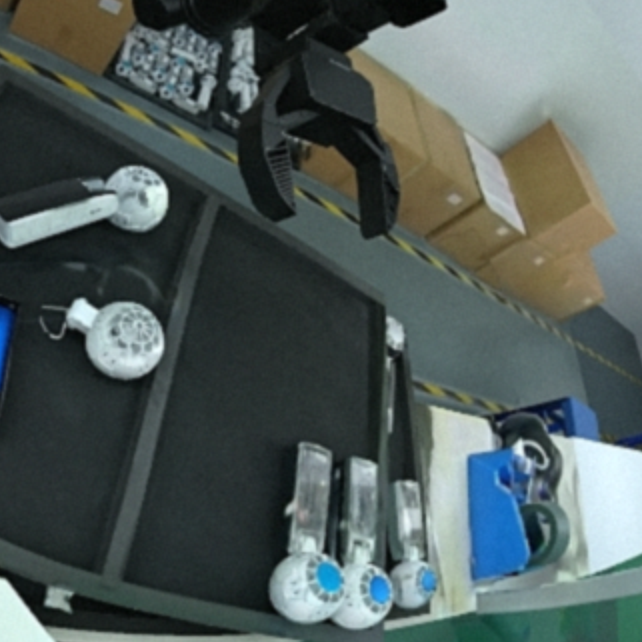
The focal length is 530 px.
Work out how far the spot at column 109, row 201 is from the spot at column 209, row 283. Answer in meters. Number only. 0.139
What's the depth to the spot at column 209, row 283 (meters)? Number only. 0.526
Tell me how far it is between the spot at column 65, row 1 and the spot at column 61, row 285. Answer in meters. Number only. 1.421
